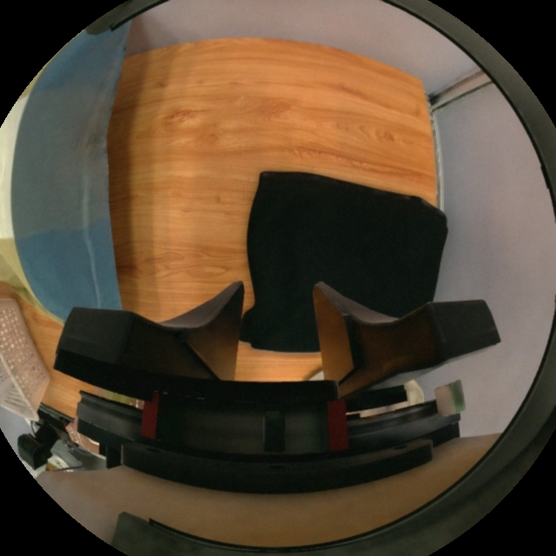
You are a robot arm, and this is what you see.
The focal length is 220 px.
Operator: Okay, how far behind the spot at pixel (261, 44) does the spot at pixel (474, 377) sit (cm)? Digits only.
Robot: 3.9
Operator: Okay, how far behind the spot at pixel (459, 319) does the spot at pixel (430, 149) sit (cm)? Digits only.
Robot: 20.0
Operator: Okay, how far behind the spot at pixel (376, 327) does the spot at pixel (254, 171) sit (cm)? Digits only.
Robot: 16.4
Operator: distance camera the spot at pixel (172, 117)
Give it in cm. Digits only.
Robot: 19.4
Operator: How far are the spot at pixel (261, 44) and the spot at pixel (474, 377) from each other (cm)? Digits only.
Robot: 58.4
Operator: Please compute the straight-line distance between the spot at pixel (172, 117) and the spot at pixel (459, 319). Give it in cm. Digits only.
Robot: 30.9
